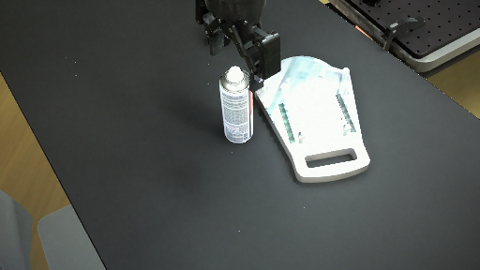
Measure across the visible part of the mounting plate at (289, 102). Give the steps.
True size ≈ 15.9 cm
Edges: (272, 128), (356, 109)
Apparent size = sqrt((356 - 272)^2 + (128 - 109)^2) = 86 px
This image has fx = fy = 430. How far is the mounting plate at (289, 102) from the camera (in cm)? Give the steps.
Depth = focal length * true size / apparent size = 430 * 15.9 / 86 = 79.5 cm
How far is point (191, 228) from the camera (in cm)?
68.6
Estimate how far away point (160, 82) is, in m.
0.871
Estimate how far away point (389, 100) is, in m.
0.823
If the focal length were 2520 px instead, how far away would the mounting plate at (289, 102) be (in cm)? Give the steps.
Depth = focal length * true size / apparent size = 2520 * 15.9 / 86 = 465.9 cm
